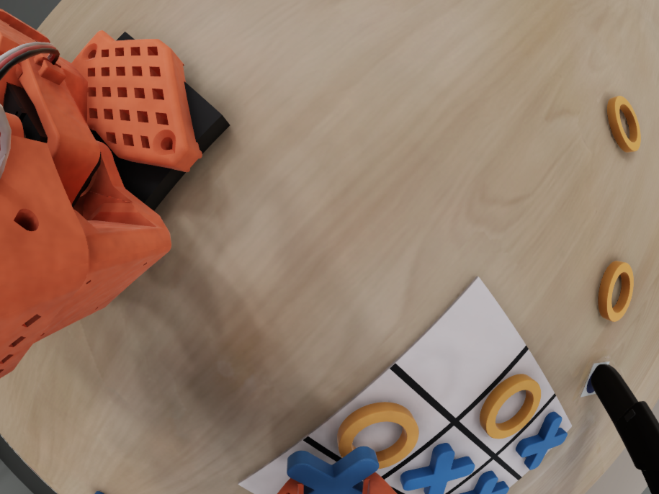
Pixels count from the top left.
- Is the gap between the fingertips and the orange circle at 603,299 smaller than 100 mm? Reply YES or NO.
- NO.
